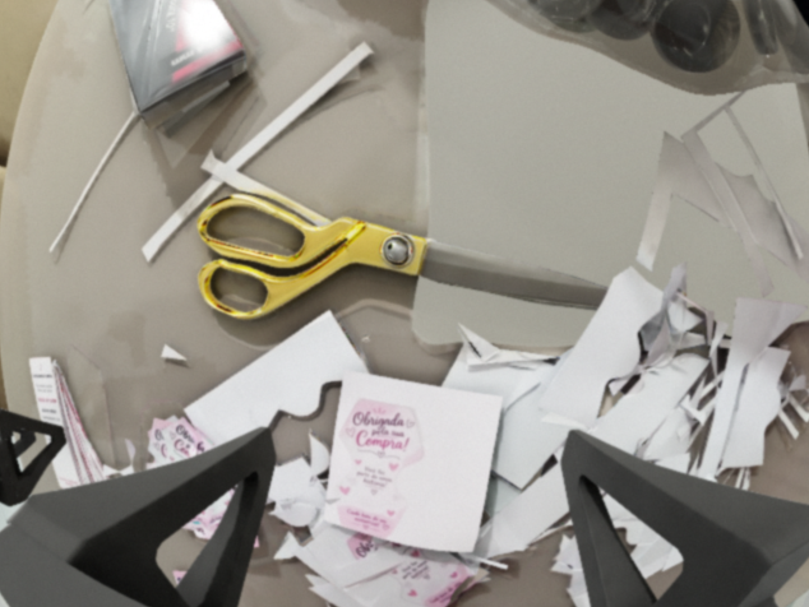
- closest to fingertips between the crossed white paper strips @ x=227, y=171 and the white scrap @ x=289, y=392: The white scrap
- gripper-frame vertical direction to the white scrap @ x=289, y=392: Down
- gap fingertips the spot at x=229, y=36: 272 mm
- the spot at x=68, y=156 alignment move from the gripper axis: 315 mm left and 111 mm up
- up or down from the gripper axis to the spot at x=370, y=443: Down
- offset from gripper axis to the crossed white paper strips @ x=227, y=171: 123 mm left and 81 mm up
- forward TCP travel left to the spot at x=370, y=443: 77 mm
